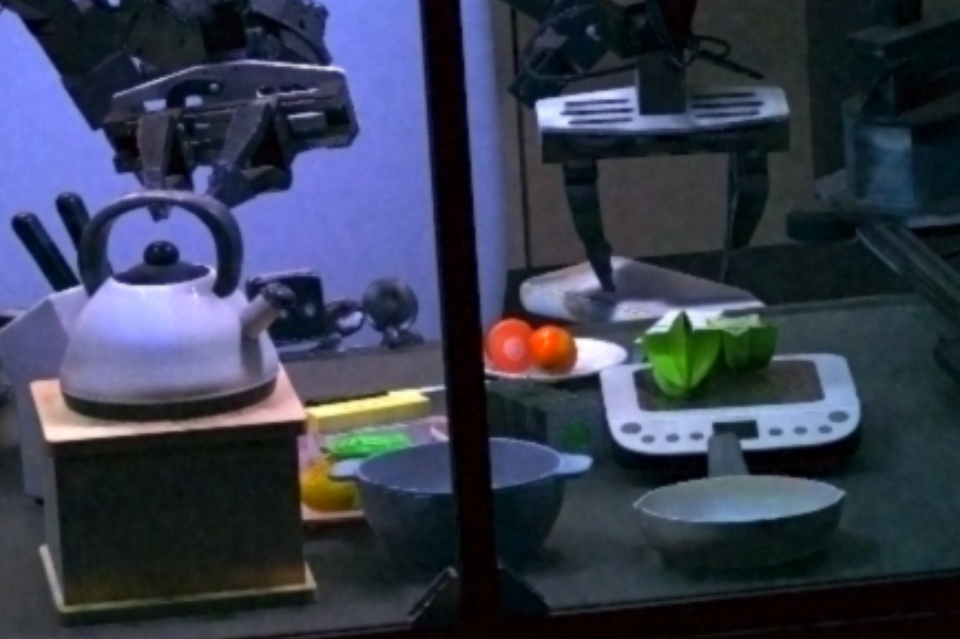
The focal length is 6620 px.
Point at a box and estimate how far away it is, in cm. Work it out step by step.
Position in the image: (224, 540)
Endpoints: (44, 504), (300, 486)
Span in pixels = sqrt((300 - 44)^2 + (504 - 486)^2) = 257 px
True span: about 15.2 cm
Depth = focal length * true span / span in pixels = 6620 * 15.2 / 257 = 391.5 cm
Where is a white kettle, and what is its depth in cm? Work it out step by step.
Position in the image: (111, 365)
Endpoints: (165, 422), (199, 193)
Span in pixels = sqrt((199 - 165)^2 + (422 - 193)^2) = 232 px
True span: about 13.3 cm
Depth = focal length * true span / span in pixels = 6620 * 13.3 / 232 = 379.5 cm
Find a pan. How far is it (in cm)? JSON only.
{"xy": [731, 500], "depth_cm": 386.7}
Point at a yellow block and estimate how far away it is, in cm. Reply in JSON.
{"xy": [317, 423], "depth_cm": 406.4}
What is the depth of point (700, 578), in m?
3.775
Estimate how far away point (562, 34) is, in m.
4.702
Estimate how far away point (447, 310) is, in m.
3.614
